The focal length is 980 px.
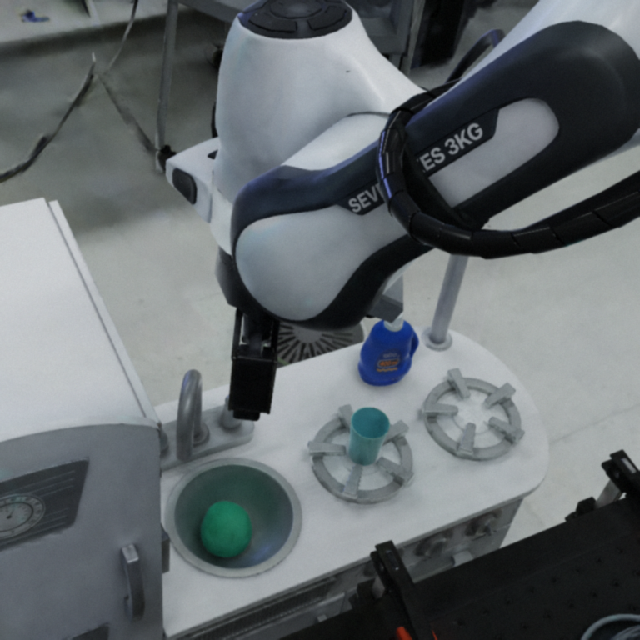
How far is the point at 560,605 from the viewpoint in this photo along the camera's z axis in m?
0.856

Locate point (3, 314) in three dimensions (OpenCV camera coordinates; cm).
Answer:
(-27.8, -0.5, 85.8)

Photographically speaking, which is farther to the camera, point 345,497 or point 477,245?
point 345,497

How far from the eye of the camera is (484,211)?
1.508 ft

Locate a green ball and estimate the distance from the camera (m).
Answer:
(221, 518), 1.180 m

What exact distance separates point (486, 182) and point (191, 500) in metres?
0.853

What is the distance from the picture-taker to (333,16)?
0.576m

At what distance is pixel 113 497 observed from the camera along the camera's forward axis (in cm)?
82.8

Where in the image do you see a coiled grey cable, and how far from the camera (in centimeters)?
[627, 617], 82.9 centimeters

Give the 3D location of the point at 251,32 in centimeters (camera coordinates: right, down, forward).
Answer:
(-4.0, -16.8, 57.1)

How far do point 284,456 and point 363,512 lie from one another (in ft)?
0.410

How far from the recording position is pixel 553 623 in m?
0.844

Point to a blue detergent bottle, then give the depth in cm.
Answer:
(393, 363), 130.6 cm

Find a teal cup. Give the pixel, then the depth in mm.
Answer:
(367, 431), 1243 mm

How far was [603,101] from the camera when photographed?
0.409 metres

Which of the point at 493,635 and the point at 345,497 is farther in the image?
the point at 345,497

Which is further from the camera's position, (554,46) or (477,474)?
(477,474)

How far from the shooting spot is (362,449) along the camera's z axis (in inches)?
47.41

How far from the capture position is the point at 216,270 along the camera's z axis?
2.434 feet

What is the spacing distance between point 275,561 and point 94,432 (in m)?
0.454

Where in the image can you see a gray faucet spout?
(189, 394)

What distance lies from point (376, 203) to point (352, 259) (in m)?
0.038
